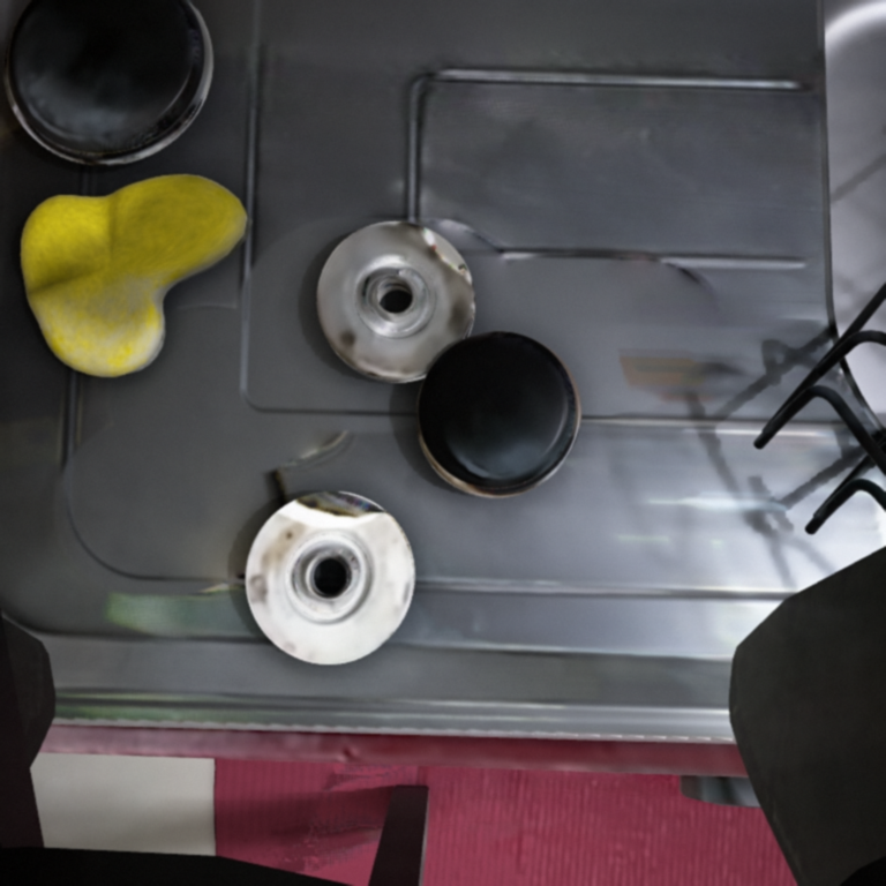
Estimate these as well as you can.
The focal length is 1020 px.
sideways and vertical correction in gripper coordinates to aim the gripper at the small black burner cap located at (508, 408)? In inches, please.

1.3 right; 2.8 down

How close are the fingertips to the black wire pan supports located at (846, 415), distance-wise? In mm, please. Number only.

284

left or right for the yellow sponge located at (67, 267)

left

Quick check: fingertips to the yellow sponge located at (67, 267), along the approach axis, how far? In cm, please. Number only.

32.0

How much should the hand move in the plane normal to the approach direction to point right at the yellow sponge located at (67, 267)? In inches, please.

6.0 left; 0.8 down

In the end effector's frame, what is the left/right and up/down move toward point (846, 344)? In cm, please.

16.6 right; 4.3 down

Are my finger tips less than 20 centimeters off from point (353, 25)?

no

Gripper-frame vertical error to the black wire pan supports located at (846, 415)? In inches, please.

2.2 down

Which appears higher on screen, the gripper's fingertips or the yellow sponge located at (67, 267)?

the yellow sponge located at (67, 267)

